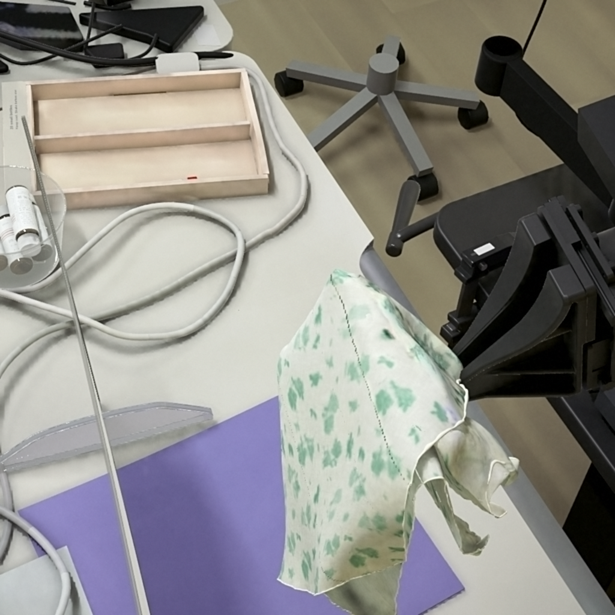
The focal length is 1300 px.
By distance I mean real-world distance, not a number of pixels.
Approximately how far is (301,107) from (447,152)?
303 millimetres

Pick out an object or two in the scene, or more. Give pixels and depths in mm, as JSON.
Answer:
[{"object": "small bottle", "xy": [17, 202], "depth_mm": 1312}, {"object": "white cables", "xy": [163, 63], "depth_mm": 1535}, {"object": "transparent screen", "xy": [62, 436], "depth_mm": 1180}, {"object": "green patterned cloth", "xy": [408, 397], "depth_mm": 655}]

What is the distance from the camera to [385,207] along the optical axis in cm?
242.2

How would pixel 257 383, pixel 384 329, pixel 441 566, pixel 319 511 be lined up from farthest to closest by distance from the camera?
1. pixel 257 383
2. pixel 441 566
3. pixel 319 511
4. pixel 384 329

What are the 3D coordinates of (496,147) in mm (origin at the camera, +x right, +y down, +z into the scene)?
(369, -312, 2541)

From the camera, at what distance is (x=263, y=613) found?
112.6 cm

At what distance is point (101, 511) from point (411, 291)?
1204 mm

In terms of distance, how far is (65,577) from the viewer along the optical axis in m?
1.105

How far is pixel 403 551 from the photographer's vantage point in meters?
0.684

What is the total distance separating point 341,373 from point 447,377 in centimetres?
5.7

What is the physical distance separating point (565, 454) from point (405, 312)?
1.457 metres

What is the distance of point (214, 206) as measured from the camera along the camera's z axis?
1.420 metres

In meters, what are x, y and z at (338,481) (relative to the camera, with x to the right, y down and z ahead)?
(0.017, 0.094, 0.702)

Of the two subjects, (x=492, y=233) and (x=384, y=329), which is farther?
(x=492, y=233)

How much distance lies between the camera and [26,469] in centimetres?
120.1

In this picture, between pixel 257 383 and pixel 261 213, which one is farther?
pixel 261 213

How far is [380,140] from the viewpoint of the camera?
2532 millimetres

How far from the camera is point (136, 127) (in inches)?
58.51
